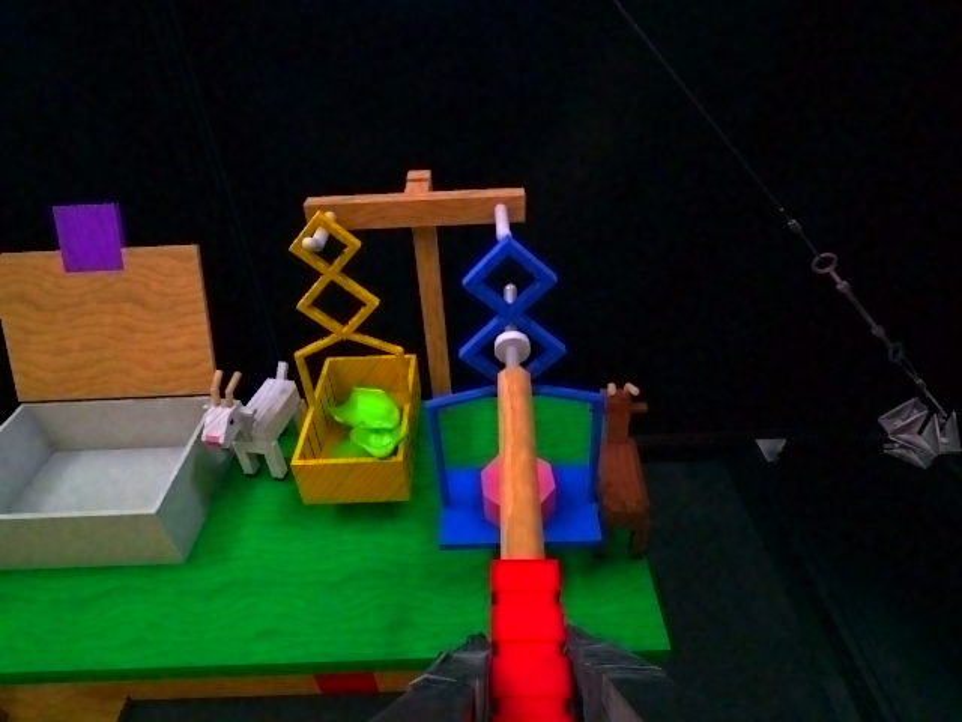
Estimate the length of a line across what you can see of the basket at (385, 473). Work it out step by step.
True size ~ 14.1 cm
Opposite edges: (354, 236), (356, 502)
Size in pixels = sqrt((356 - 354)**2 + (502 - 236)**2) = 266 px
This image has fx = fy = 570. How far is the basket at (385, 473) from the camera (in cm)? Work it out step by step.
Depth = focal length * true size / size in pixels = 570 * 14.1 / 266 = 30.2 cm
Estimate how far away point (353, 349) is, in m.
0.497
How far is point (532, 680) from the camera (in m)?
0.117
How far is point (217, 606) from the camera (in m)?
0.287
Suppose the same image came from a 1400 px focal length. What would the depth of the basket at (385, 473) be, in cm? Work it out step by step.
Depth = focal length * true size / size in pixels = 1400 * 14.1 / 266 = 74.2 cm
